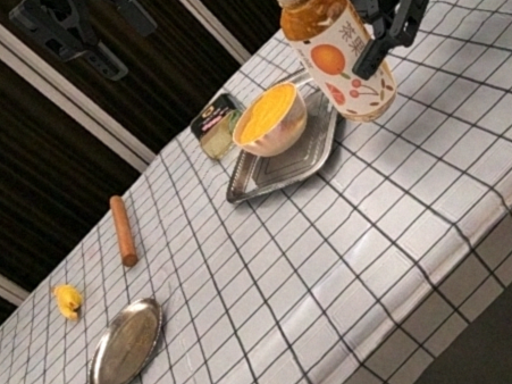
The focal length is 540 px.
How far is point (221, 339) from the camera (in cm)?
60.0
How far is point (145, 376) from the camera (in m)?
0.654
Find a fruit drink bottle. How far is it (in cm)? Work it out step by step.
Pixel: (327, 34)
Edge pixels: (307, 71), (368, 32)
Span in the image = √((368 − 307)² + (71 − 32)²) = 72 px
True span ≈ 7.3 cm
Depth = focal length × true span / span in the image = 540 × 7.3 / 72 = 54.8 cm
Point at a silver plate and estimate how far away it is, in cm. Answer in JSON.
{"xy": [105, 370], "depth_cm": 72.3}
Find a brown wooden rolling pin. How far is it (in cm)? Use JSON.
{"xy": [129, 255], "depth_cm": 85.3}
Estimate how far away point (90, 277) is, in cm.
95.5
